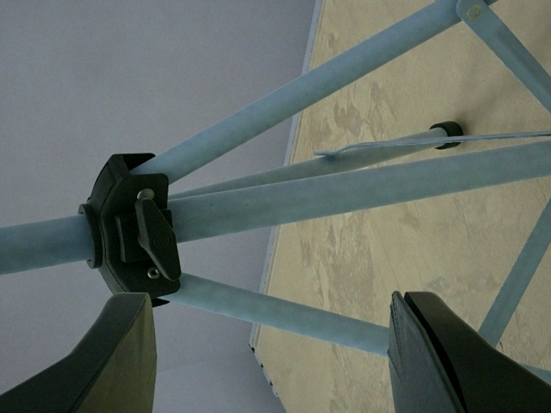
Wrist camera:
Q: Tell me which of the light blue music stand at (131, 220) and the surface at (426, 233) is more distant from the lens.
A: It's the surface at (426, 233).
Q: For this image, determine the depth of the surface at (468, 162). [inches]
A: The depth is 16.5 in.
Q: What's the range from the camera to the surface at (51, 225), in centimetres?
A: About 34.4 cm.
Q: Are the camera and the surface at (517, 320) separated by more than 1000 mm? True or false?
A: False.
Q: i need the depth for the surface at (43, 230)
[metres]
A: About 0.341 m from the camera.
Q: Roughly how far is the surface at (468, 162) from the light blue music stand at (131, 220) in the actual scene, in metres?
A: It's about 0.171 m.
